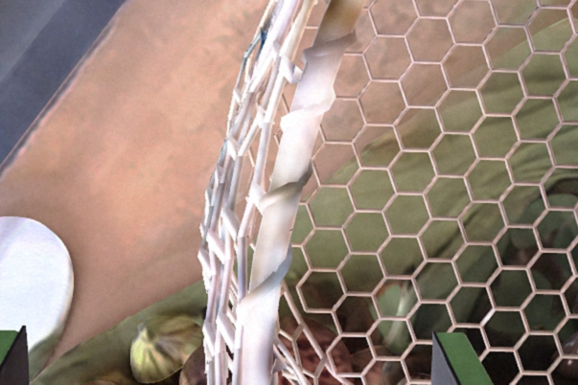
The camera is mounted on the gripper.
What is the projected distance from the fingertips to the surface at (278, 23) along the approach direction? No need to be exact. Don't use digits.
Five inches.
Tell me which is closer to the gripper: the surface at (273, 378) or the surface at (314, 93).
The surface at (273, 378).
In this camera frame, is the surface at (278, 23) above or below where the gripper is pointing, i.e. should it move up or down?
Up.
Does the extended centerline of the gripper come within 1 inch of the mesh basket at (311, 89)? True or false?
False.
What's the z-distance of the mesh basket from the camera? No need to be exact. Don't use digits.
Eight inches.
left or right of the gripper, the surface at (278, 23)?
Right.
